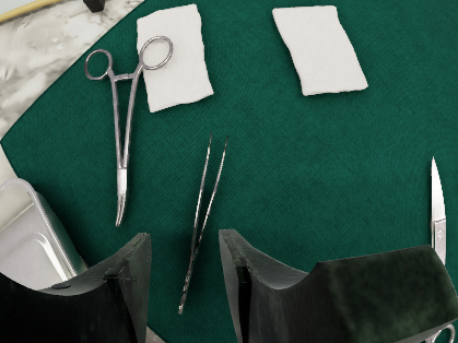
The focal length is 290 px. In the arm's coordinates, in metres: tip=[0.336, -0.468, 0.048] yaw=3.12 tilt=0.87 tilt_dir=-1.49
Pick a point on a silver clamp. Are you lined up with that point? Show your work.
Silver clamp: pixel (122, 170)
Where the gripper would land if it went straight down: (193, 223)
Gap right in the picture ≈ -0.041 m
Gap up in the picture ≈ 0.035 m
Picture right, in the arm's axes = (cos(yaw), sin(yaw)) = (cos(3.12), sin(3.12)) = (-1.000, 0.022)
Picture up, in the arm's axes = (-sin(yaw), cos(yaw)) = (-0.022, -1.000)
Move = gap right × picture right + gap up × picture up = -0.041 × (-1.000, 0.022) + 0.035 × (-0.022, -1.000) = (0.040, -0.036) m
Goal = tip + move = (0.336, -0.468) + (0.040, -0.036) = (0.376, -0.504) m
Distance to move = √(0.040² + (-0.036)²) = 0.054 m
Lined up (within 0.02 m)? 0.054 ≥ 0.02, so no
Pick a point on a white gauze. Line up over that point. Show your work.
White gauze: pixel (336, 68)
Where the gripper would land if it went straight down: (193, 223)
Gap right in the picture ≈ 0.100 m
Gap up in the picture ≈ 0.096 m
Picture right, in the arm's axes = (cos(yaw), sin(yaw)) = (cos(3.12), sin(3.12)) = (-1.000, 0.022)
Picture up, in the arm's axes = (-sin(yaw), cos(yaw)) = (-0.022, -1.000)
Move = gap right × picture right + gap up × picture up = 0.100 × (-1.000, 0.022) + 0.096 × (-0.022, -1.000) = (-0.102, -0.094) m
Goal = tip + move = (0.336, -0.468) + (-0.102, -0.094) = (0.234, -0.562) m
Distance to move = √((-0.102)² + (-0.094)²) = 0.139 m
Already lined up (within 0.02 m)? 0.139 ≥ 0.02, so no
